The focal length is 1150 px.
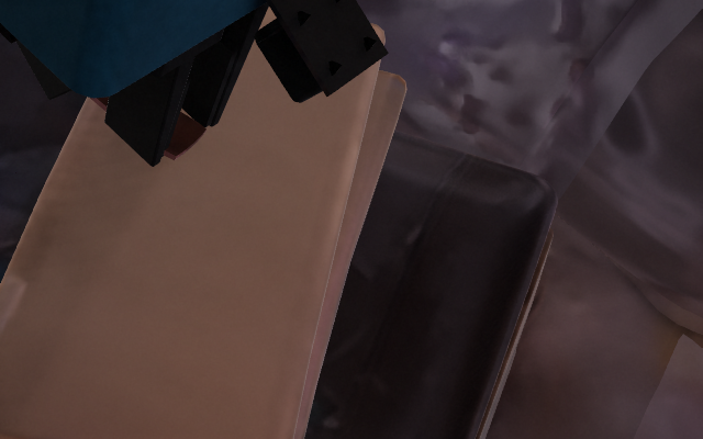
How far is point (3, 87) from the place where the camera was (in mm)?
602

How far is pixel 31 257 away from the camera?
0.431 meters

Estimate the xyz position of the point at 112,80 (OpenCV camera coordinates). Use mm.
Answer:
(-59, -34, 285)

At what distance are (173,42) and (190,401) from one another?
0.497 feet

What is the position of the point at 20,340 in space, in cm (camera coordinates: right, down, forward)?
(-11.9, 4.3, 41.2)

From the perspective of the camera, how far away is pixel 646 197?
2.374 ft

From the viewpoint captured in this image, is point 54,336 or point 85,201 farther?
point 85,201

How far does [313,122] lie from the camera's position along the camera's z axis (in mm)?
485

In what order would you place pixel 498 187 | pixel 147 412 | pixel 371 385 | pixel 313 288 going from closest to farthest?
pixel 147 412, pixel 313 288, pixel 371 385, pixel 498 187

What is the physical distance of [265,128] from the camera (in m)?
0.479

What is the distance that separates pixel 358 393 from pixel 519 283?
94 millimetres

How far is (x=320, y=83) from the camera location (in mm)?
316

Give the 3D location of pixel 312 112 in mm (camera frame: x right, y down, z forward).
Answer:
(-17, -46, 489)

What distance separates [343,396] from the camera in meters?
0.483

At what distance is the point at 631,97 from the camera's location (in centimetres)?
78.5

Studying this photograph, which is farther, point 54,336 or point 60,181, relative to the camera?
point 60,181

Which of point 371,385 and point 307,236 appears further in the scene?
point 371,385

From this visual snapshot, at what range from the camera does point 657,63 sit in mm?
814

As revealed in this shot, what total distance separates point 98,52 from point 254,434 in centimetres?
16.7

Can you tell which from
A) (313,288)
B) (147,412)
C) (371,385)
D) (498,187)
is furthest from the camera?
(498,187)

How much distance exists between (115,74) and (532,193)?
324 mm

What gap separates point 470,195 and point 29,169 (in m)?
0.218

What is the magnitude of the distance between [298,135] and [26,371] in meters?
0.148
